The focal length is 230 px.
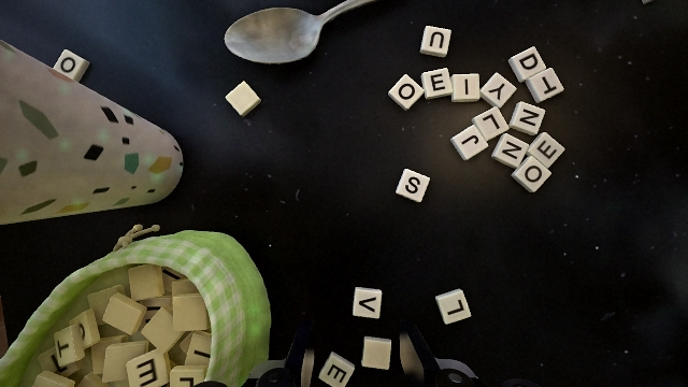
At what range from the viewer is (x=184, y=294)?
12.7 centimetres

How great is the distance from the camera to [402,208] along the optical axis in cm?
16.3

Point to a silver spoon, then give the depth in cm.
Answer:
(292,40), 16.9 cm

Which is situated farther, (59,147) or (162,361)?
(162,361)

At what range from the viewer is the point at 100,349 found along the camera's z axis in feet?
0.430

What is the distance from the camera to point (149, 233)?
0.167 m

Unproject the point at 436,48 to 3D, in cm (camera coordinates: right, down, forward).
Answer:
(6.6, -10.3, 16.3)

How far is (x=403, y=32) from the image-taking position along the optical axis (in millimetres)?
168

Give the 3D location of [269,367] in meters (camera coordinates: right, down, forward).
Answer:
(-0.028, 0.066, 0.087)

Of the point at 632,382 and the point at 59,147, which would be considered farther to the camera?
the point at 632,382

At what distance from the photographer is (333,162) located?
166 millimetres

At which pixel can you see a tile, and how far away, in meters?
(141, 371), 0.124 meters

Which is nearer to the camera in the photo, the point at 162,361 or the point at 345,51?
the point at 162,361

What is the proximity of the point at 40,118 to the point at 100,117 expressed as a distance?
2.6 cm

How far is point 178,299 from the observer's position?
0.122 m

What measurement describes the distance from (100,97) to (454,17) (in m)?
0.226

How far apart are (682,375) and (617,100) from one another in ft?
0.627

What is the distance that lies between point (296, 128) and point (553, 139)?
0.180m

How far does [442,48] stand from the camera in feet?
0.534
